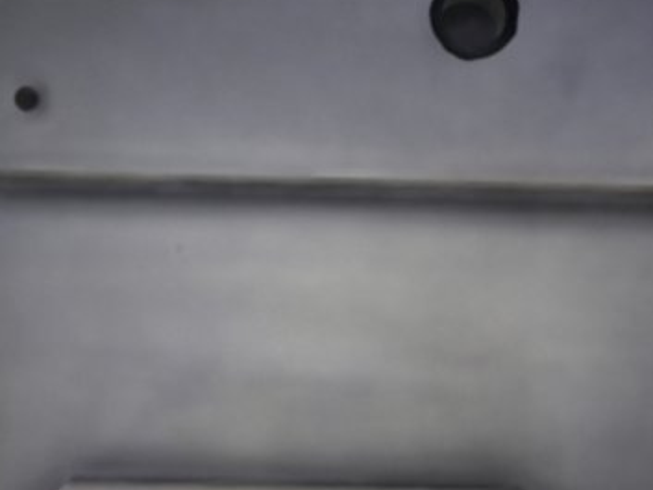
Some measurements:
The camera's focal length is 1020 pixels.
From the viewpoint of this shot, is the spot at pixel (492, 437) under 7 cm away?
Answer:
nope
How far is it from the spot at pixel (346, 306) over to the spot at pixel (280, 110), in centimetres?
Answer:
roughly 3.0 cm
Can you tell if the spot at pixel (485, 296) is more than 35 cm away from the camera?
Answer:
nope
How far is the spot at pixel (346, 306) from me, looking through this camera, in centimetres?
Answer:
roughly 15.0 cm
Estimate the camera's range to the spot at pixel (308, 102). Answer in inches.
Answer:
roughly 5.6 in
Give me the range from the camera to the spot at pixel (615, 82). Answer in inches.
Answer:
roughly 5.6 in
